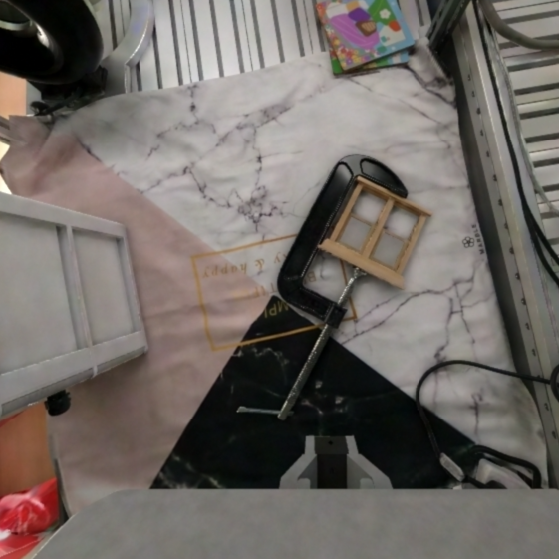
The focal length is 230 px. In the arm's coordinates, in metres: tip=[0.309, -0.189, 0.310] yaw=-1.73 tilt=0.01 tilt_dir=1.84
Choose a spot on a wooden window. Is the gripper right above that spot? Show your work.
Wooden window: pixel (381, 256)
Going straight down, the gripper lands at: (320, 339)
Error right in the picture ≈ 0.106 m
Error up in the picture ≈ 0.140 m
Picture right, in the arm's axes = (cos(yaw), sin(yaw)) = (cos(-1.73), sin(-1.73)) = (-0.159, -0.987)
Picture up, in the arm's axes = (-sin(yaw), cos(yaw)) = (0.987, -0.159)
Move = error right · picture right + error up · picture up = 0.106 · (-0.159, -0.987) + 0.140 · (0.987, -0.159) = (0.121, -0.127) m
Goal = tip + move = (0.309, -0.189) + (0.121, -0.127) = (0.430, -0.316) m
Length of the move = √(0.121² + (-0.127)²) = 0.175 m
Lined up (within 0.02 m)? 0.175 ≥ 0.02, so no
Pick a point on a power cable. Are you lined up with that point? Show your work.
Power cable: pixel (421, 381)
Going straight down, the gripper lands at: (320, 339)
Error right in the picture ≈ 0.172 m
Error up in the picture ≈ -0.073 m
Picture right, in the arm's axes = (cos(yaw), sin(yaw)) = (cos(-1.73), sin(-1.73)) = (-0.159, -0.987)
Picture up, in the arm's axes = (-sin(yaw), cos(yaw)) = (0.987, -0.159)
Move = error right · picture right + error up · picture up = 0.172 · (-0.159, -0.987) + (-0.073) · (0.987, -0.159) = (-0.099, -0.158) m
Goal = tip + move = (0.309, -0.189) + (-0.099, -0.158) = (0.210, -0.347) m
Length of the move = √((-0.099)² + (-0.158)²) = 0.186 m
Lined up (within 0.02 m)? 0.186 ≥ 0.02, so no
